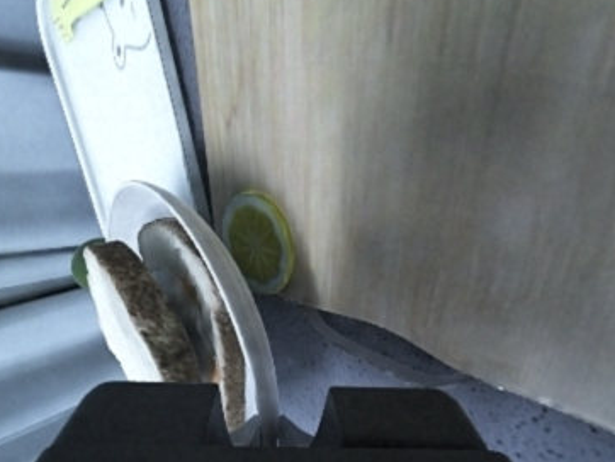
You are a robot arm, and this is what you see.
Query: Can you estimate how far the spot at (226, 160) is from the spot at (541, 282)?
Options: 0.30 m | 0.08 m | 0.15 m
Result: 0.15 m
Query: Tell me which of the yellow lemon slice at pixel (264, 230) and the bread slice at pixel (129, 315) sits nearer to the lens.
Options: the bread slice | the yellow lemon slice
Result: the bread slice
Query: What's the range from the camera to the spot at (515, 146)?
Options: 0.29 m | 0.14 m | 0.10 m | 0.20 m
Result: 0.10 m
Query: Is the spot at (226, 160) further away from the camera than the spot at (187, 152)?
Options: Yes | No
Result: No
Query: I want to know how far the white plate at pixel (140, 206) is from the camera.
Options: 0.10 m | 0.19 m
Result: 0.19 m
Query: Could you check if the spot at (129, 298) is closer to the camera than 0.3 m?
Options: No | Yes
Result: Yes
